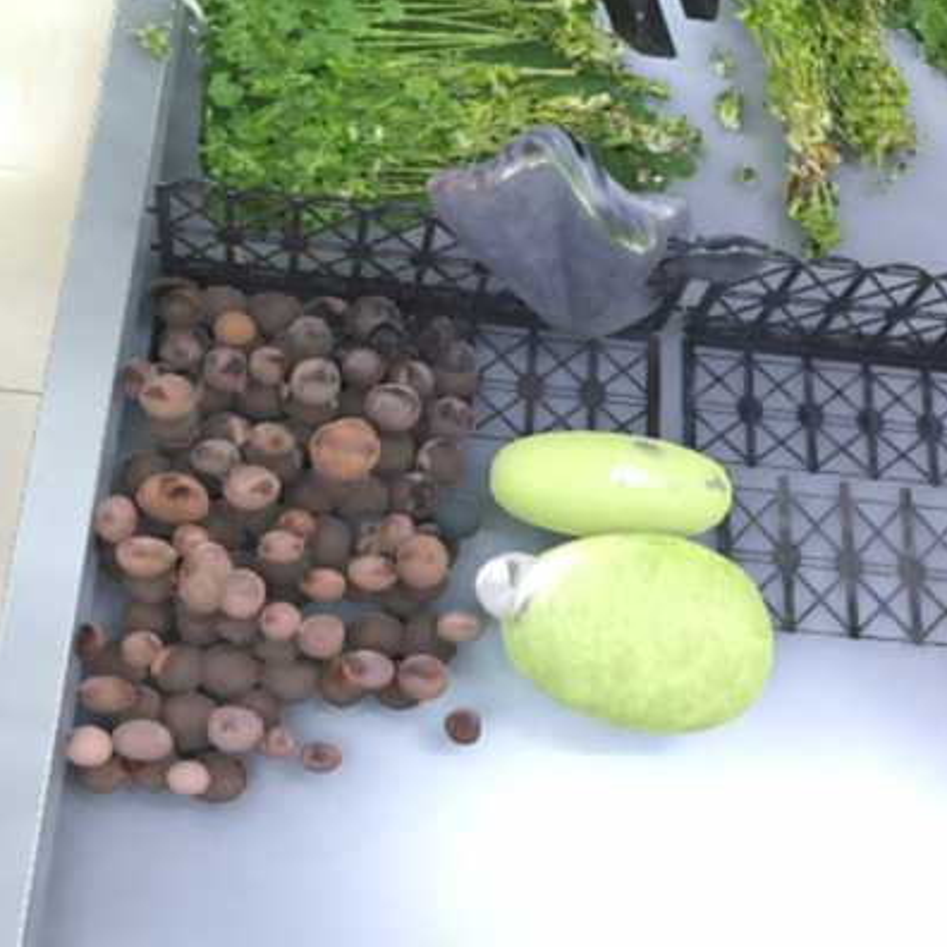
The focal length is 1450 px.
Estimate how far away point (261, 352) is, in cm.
95.5
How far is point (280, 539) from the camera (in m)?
0.892
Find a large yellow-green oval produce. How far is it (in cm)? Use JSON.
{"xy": [677, 634], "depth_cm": 82.5}
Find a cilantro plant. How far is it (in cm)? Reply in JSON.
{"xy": [520, 115], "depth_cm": 102.8}
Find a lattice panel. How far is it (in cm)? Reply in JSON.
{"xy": [850, 572], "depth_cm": 97.1}
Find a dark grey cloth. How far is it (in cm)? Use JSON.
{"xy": [603, 230], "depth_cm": 88.0}
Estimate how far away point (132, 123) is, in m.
1.005
